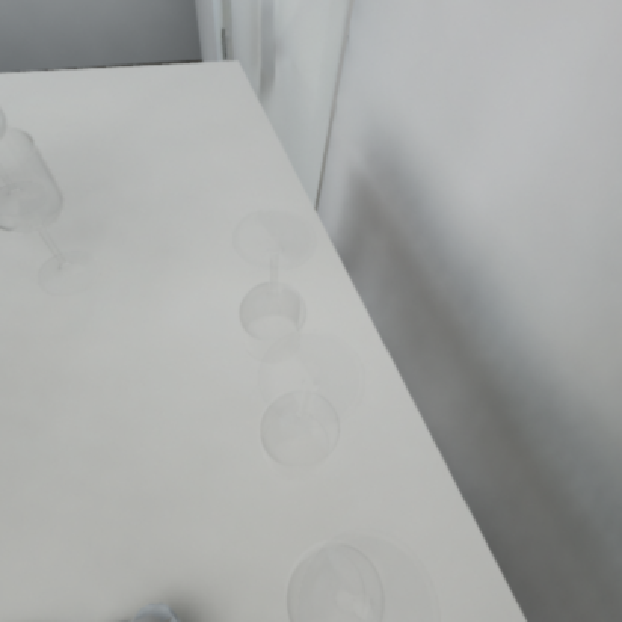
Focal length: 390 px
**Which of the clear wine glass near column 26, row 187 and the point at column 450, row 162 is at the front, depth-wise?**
The clear wine glass near column 26, row 187 is closer to the camera.

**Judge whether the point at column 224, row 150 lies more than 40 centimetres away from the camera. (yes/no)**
yes

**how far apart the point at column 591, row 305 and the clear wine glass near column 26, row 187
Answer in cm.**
Around 47.7 centimetres, point to point.

